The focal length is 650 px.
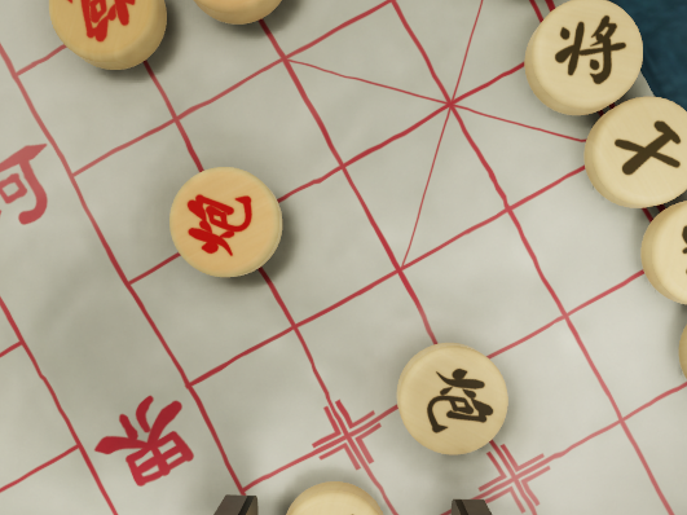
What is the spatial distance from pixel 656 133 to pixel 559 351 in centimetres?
5.5

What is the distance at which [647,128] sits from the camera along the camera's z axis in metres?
0.149

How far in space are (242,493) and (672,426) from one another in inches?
4.18

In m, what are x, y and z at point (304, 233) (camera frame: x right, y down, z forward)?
(-0.009, -0.006, 0.159)

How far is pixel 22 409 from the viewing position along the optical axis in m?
0.159

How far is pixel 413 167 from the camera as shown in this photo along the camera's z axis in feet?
0.520

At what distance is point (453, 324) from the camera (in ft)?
0.519

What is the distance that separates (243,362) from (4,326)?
0.193 feet

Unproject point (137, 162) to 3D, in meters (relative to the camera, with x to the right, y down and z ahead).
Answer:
(-0.050, -0.023, 0.159)

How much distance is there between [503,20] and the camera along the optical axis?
159 millimetres

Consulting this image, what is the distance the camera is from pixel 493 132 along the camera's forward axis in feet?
0.520

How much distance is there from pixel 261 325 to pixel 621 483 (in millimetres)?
96

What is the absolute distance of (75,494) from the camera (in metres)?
0.158

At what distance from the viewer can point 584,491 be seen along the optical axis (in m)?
0.157

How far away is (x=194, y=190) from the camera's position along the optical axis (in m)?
0.150

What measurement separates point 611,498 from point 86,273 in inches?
5.46

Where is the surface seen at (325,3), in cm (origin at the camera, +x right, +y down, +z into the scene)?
(-0.4, -6.1, 15.9)

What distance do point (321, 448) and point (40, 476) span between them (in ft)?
0.228
